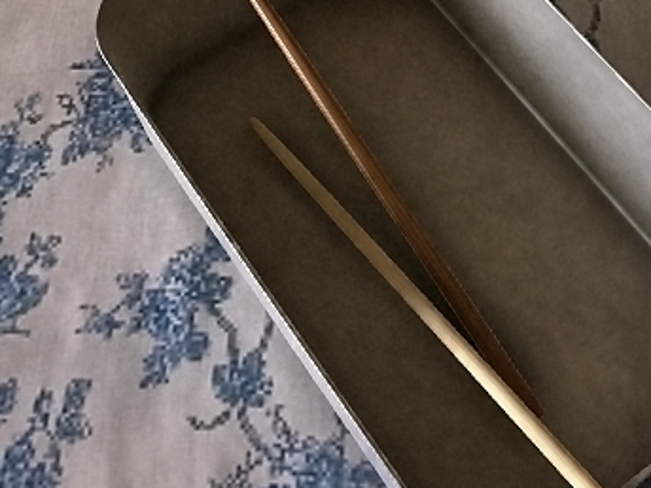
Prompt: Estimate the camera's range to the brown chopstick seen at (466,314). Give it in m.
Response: 0.289

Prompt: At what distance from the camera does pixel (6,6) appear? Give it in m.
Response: 0.375

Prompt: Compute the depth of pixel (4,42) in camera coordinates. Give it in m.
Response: 0.367

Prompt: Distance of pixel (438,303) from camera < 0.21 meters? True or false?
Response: false

